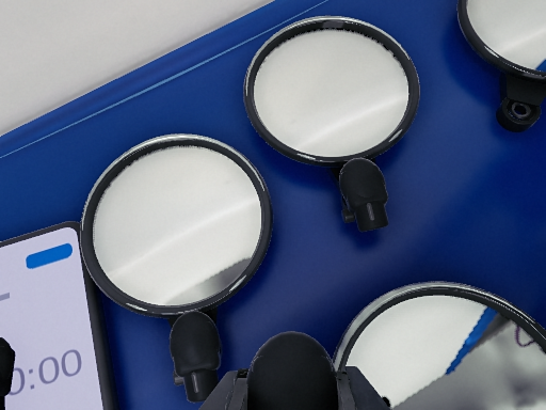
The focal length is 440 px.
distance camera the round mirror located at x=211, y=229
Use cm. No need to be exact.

It's 18 cm away.

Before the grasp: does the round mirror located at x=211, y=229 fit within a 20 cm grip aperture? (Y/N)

Y.

